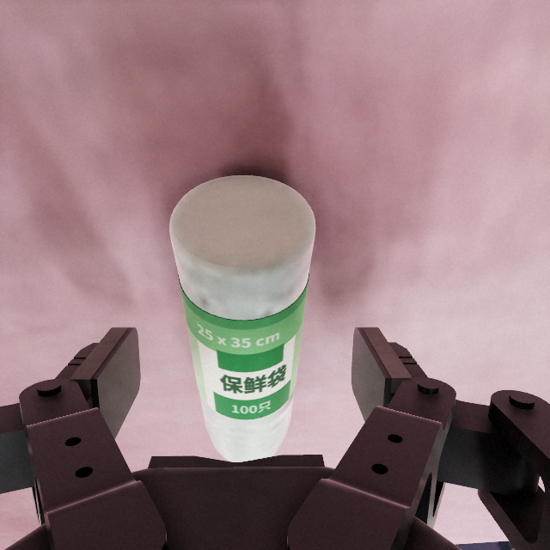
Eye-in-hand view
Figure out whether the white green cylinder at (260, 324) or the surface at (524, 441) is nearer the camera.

the surface at (524, 441)

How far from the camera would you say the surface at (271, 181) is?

4.8 in

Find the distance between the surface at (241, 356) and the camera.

5.0 in

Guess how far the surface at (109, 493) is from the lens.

2.5 in

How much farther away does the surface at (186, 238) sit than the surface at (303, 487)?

1.2 in

